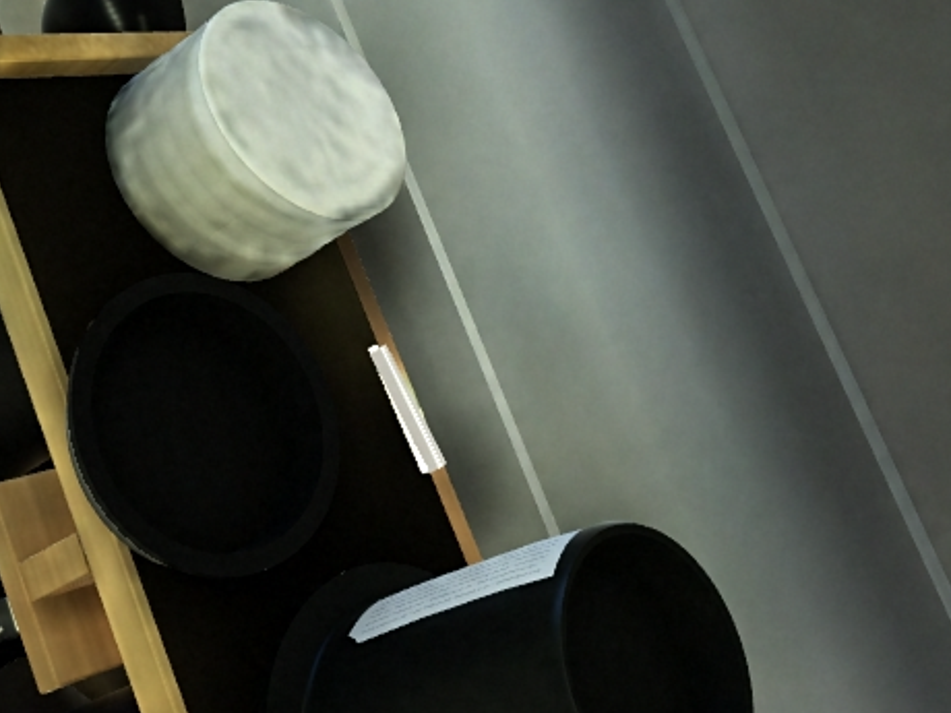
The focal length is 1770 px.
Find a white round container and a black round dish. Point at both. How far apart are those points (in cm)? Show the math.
White round container: pixel (249, 118), depth ≈ 44.1 cm
Black round dish: pixel (236, 430), depth ≈ 44.3 cm
Difference across the image ≈ 7.8 cm
Depth difference = 44.3 - 44.1 = 0.2 cm
Straight-line distance = sqrt(difference across the image^2 + depth difference^2) = sqrt(7.8^2 + 0.2^2) = 7.8 cm
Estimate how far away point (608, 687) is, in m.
0.398
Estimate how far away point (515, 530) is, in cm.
50.8
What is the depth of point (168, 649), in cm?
40.3
